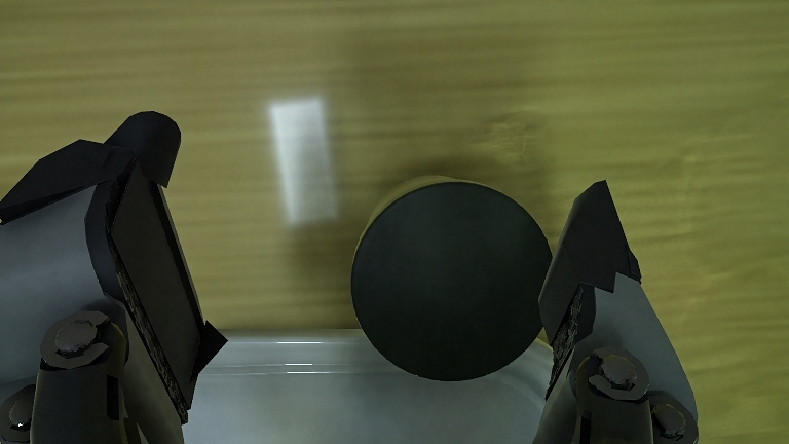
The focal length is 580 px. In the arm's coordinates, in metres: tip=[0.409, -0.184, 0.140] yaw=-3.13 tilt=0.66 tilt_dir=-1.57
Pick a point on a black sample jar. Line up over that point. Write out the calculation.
Black sample jar: pixel (473, 294)
Going straight down, the gripper lands at: (378, 163)
Offset right in the image ≈ 0.030 m
Offset up in the image ≈ -0.035 m
Image right, in the arm's axes = (cos(yaw), sin(yaw)) = (cos(-3.13), sin(-3.13)) = (-1.000, -0.012)
Image up, in the arm's axes = (-sin(yaw), cos(yaw)) = (0.012, -1.000)
Move = offset right * image right + offset up * image up = 0.030 * (-1.000, -0.012) + (-0.035) * (0.012, -1.000) = (-0.030, 0.035) m
New position = tip + move = (0.409, -0.184) + (-0.030, 0.035) = (0.379, -0.149) m
Distance to move = sqrt((-0.030)^2 + 0.035^2) = 0.046 m
Lined up already (within 0.02 m)? 0.046 >= 0.02, so no
